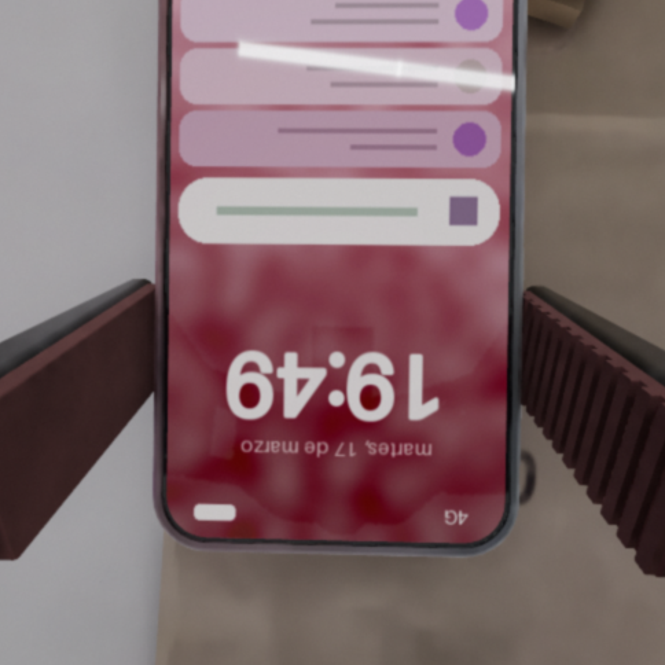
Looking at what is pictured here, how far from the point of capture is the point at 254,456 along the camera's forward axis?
0.303ft

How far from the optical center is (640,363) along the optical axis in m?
0.061

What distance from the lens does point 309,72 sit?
9.6cm

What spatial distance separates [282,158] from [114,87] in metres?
0.104

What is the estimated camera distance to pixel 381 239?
0.309 ft

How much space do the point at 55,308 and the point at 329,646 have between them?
0.148m

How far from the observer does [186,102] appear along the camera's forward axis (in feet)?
0.317

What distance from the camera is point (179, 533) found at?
0.091m

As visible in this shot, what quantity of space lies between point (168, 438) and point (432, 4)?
0.331ft

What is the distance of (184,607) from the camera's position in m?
0.153

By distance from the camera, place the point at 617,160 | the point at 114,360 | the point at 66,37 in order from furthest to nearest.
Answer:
1. the point at 66,37
2. the point at 617,160
3. the point at 114,360

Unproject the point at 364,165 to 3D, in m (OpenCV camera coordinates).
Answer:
(0.006, -0.033, 0.095)

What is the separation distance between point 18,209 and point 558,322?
0.174 meters

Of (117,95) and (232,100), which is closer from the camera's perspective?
(232,100)

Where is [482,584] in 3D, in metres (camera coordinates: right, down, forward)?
(0.049, 0.082, 0.147)

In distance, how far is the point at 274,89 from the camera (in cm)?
9.6

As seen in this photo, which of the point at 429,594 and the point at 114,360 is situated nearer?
the point at 114,360

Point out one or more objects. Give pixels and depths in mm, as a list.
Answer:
- phone (313,65): 96 mm
